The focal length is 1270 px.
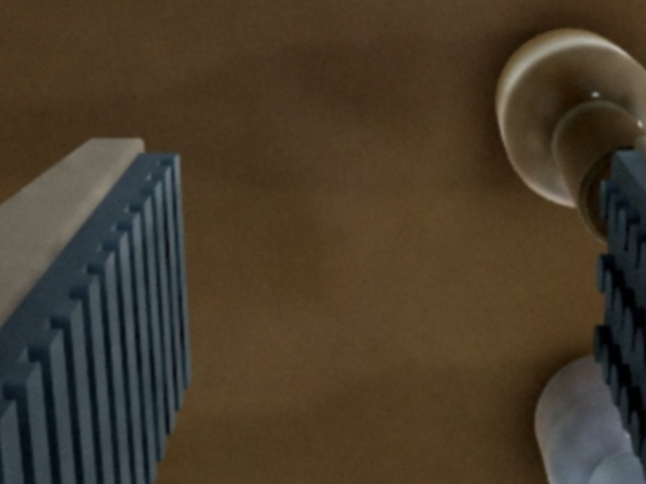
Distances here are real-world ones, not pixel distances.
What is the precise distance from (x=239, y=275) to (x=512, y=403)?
2.51 inches

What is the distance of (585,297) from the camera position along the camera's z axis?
0.259 metres

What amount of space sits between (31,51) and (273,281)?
2.57 inches

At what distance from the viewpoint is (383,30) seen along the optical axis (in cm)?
24.5

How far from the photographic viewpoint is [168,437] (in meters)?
0.274

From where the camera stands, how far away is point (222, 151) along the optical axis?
254 mm

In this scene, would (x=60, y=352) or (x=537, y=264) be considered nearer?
(x=60, y=352)

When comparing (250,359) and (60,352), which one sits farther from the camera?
(250,359)

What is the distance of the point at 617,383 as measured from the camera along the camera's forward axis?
0.299 feet

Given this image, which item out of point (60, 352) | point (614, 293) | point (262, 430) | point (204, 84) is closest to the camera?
point (60, 352)

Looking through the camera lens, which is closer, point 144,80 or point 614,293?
point 614,293

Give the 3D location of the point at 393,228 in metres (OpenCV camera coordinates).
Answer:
(0.014, -0.003, 0.257)

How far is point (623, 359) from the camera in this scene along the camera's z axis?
9.4cm

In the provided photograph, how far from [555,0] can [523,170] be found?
43 mm

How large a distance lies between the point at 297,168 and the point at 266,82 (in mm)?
18

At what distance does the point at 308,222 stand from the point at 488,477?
0.069 meters

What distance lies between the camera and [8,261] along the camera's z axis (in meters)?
0.071

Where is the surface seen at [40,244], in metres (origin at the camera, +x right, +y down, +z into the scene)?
(-0.016, 0.000, 0.074)

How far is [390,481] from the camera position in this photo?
0.274 meters

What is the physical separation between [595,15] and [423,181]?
47mm

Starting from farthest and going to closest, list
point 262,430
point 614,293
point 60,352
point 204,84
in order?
point 262,430 > point 204,84 > point 614,293 > point 60,352

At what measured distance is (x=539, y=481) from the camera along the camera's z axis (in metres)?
0.273

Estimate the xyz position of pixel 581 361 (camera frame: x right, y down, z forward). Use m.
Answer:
(0.053, 0.025, 0.260)
